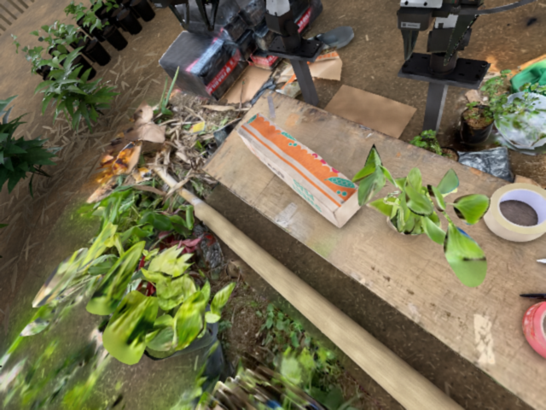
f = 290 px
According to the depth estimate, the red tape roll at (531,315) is four hundred ninety-eight millimetres from the camera.
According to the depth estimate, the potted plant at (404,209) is five hundred twenty-six millimetres from the camera.
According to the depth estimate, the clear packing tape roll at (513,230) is five hundred fifty millimetres from the camera.
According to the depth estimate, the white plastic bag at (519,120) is eight hundred sixty-six millimetres from the camera.
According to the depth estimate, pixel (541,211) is five hundred seventy-one millimetres from the camera.
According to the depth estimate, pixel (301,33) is one thousand five hundred four millimetres from the camera.
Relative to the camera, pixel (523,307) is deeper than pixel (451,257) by one hundred thirty-eight millimetres.
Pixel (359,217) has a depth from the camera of seven hundred fifteen millimetres.
